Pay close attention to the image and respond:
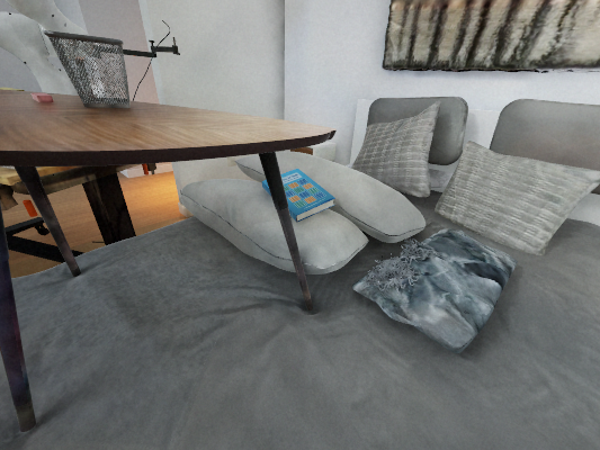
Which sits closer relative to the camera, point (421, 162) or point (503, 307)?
point (503, 307)

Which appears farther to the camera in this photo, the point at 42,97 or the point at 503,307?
the point at 503,307

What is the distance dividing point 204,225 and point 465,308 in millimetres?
936

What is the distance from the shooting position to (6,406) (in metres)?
0.532

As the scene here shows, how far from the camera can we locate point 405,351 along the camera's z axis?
584mm

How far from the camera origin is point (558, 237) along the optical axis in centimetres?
107.2

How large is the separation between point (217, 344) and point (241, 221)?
39.0cm

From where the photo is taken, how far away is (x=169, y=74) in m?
1.810

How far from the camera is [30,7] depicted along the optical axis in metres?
0.808

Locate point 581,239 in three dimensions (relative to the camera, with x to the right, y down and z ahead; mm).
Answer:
(1299, 65, 1049)

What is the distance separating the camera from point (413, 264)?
757 millimetres

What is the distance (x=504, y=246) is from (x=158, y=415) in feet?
4.294

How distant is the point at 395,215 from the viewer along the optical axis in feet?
3.083

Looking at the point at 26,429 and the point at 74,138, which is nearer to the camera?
the point at 74,138

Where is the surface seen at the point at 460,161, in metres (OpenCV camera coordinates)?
(0.826, -0.322, 1.212)

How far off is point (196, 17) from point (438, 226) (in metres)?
2.086

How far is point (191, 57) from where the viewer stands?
186.7 cm
